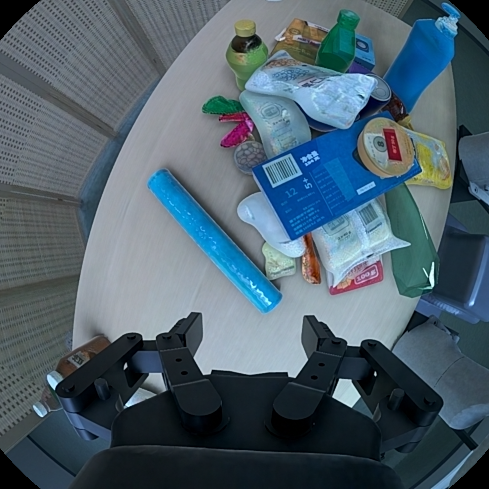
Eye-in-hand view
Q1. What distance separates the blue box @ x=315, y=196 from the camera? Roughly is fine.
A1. 10 inches

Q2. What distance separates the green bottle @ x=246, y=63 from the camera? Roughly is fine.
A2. 10 inches

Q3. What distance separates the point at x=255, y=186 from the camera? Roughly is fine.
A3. 14 inches

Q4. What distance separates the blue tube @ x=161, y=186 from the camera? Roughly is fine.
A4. 13 inches

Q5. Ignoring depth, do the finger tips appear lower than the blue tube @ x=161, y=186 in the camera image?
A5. yes

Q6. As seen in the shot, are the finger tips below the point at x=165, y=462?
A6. no

